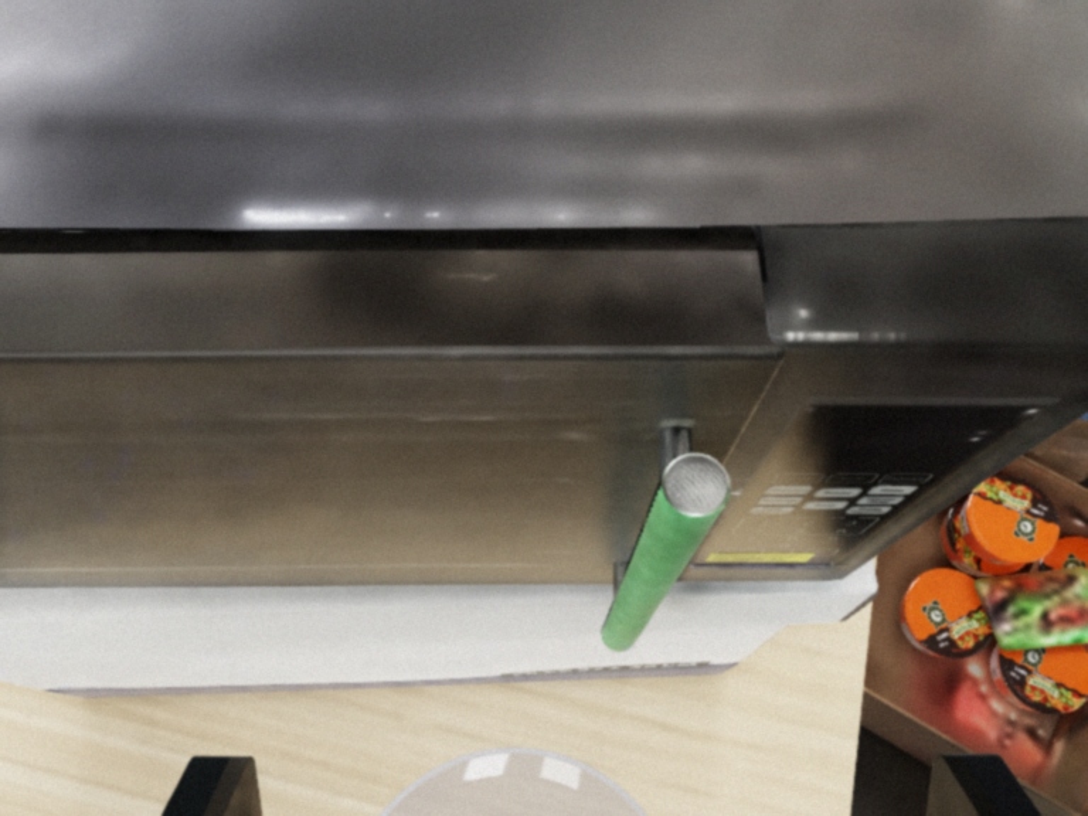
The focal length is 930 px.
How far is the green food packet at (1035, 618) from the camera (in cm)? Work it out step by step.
Physical size ≈ 11.3 cm
Edge pixels: (1030, 572), (1039, 647)
Size in pixels = √((1039 - 1030)² + (647 - 572)²) = 76 px
Depth = focal length · physical size / size in pixels = 930 · 11.3 / 76 = 138.3 cm
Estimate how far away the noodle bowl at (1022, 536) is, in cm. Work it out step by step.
Physical size ≈ 14.1 cm
Edge pixels: (1009, 476), (1009, 565)
Size in pixels = 565 - 476 = 89 px
Depth = focal length · physical size / size in pixels = 930 · 14.1 / 89 = 147.3 cm
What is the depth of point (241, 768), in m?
0.11
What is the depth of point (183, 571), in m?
0.38
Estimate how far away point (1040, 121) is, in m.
0.20
